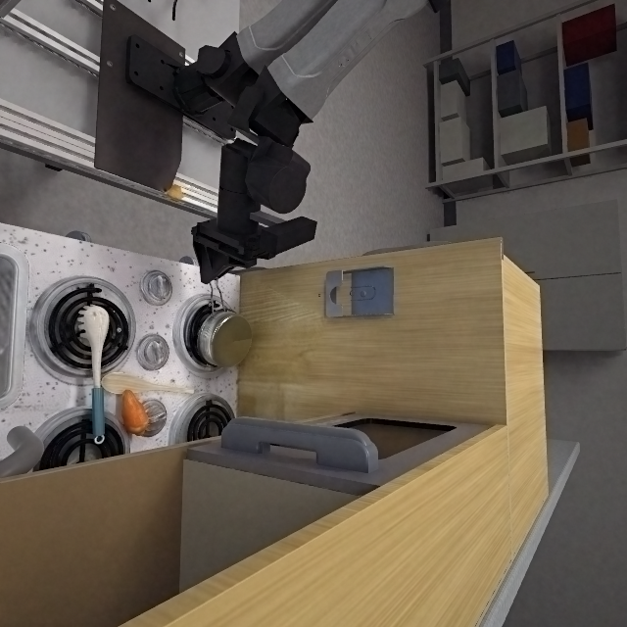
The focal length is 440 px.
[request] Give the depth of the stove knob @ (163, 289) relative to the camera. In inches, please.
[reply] The distance between the lens and the stove knob @ (163, 289) is 25.5 inches.
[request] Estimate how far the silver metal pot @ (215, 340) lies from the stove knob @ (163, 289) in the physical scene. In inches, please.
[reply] The real-world distance between the stove knob @ (163, 289) and the silver metal pot @ (215, 340) is approximately 4.2 inches.
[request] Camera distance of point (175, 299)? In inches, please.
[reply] The camera sees point (175, 299) at a depth of 27.2 inches.
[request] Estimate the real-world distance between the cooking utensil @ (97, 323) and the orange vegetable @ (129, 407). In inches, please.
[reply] The cooking utensil @ (97, 323) and the orange vegetable @ (129, 407) sit about 4.9 inches from each other.
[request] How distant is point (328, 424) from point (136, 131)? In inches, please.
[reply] Between point (136, 131) and point (328, 424), the distance is 18.6 inches.
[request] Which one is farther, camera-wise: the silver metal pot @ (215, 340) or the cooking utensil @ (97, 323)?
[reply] In this photo, of the silver metal pot @ (215, 340) and the cooking utensil @ (97, 323), the more distant one is the silver metal pot.
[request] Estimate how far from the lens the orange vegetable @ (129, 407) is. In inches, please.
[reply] The orange vegetable @ (129, 407) lies at roughly 23.3 inches from the camera.
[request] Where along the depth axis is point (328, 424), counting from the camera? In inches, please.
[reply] The depth of point (328, 424) is 21.2 inches.
